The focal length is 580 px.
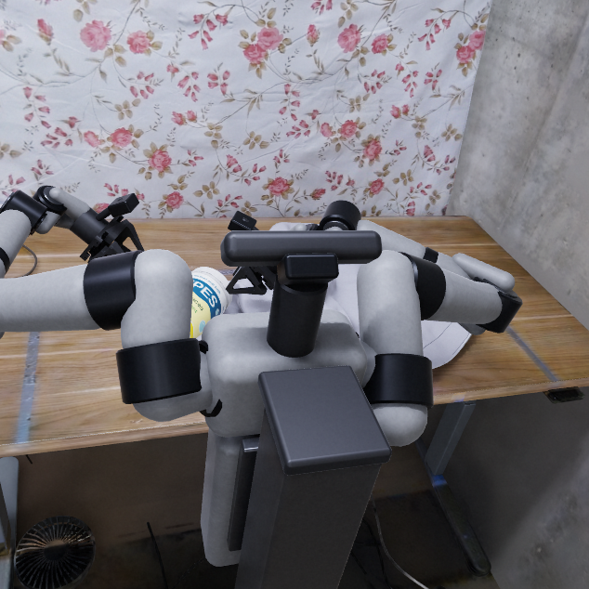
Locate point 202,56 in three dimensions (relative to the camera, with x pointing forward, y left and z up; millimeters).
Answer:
(1360, 216, 556)

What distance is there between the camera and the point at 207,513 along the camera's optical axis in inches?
32.96

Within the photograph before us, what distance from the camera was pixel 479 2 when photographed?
1520mm

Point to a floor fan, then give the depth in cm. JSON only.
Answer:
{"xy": [46, 564], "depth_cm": 155.8}

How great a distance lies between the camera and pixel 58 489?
1.84 meters

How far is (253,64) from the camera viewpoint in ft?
4.64

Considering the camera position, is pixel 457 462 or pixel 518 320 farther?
pixel 457 462

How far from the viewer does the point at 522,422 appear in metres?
1.66

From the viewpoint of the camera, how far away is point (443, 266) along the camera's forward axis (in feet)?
3.19

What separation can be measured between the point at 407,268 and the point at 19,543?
1411 mm

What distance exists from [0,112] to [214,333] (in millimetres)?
928

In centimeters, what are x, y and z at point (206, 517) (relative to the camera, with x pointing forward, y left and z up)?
(84.8, 12.8, -32.3)

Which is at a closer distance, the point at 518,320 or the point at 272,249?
the point at 272,249

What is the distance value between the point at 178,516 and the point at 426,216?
121.3 cm

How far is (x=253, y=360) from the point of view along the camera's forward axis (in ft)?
2.19

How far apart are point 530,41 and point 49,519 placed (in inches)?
74.34

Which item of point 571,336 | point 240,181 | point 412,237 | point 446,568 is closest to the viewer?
point 571,336

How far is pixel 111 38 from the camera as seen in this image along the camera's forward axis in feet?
4.19
